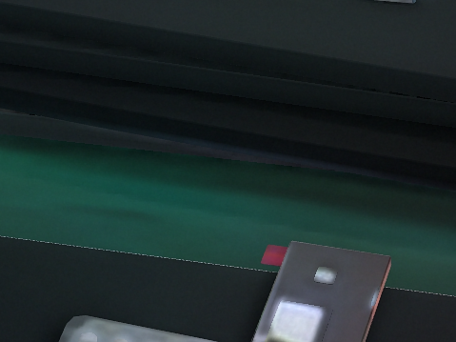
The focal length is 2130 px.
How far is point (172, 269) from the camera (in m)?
0.72
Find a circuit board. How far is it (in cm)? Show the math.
Location: (329, 290)
Edges: (271, 291), (377, 304)
Size in the image = √((377 - 271)² + (304 - 291)²) = 107 px
True size ≈ 3.6 cm
Depth = focal length · true size / size in the image = 2130 · 3.6 / 107 = 71.7 cm
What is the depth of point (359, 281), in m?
0.70
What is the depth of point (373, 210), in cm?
77.9
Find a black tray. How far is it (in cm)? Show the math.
Location: (443, 170)
Edges: (211, 147), (220, 94)
Size in the image = √((220 - 211)² + (147 - 94)²) = 54 px
True size ≈ 2.0 cm
Depth = focal length · true size / size in the image = 2130 · 2.0 / 54 = 78.9 cm
